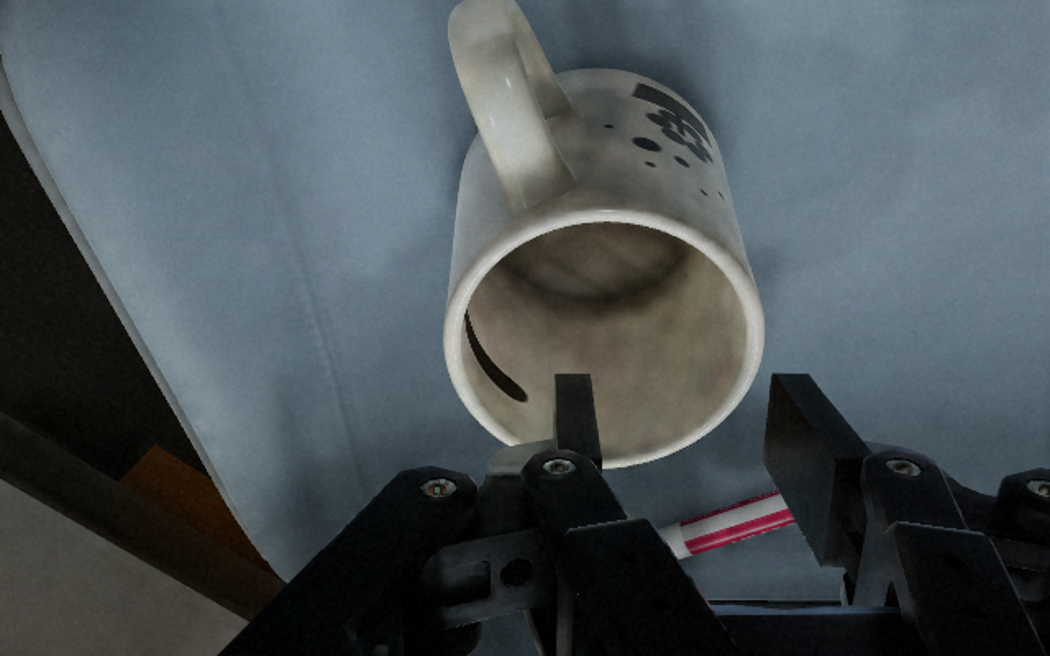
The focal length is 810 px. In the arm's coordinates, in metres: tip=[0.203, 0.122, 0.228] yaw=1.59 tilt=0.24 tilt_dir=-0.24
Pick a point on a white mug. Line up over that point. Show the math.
White mug: at (609, 256)
Going straight down, the gripper lands at: (642, 162)
Offset right in the image ≈ -0.010 m
Offset up in the image ≈ -0.039 m
Image right, in the arm's axes = (cos(yaw), sin(yaw)) = (cos(1.59), sin(1.59)) = (-0.019, 1.000)
Image up, in the arm's axes = (-sin(yaw), cos(yaw)) = (-1.000, -0.019)
Move = offset right × image right + offset up × image up = -0.010 × (-0.019, 1.000) + (-0.039) × (-1.000, -0.019) = (0.039, -0.009) m
Target = tip + move = (0.203, 0.122) + (0.039, -0.009) = (0.242, 0.113) m
Distance to move = √(0.039² + (-0.009)²) = 0.040 m
Lined up already (within 0.02 m)? 0.040 ≥ 0.02, so no
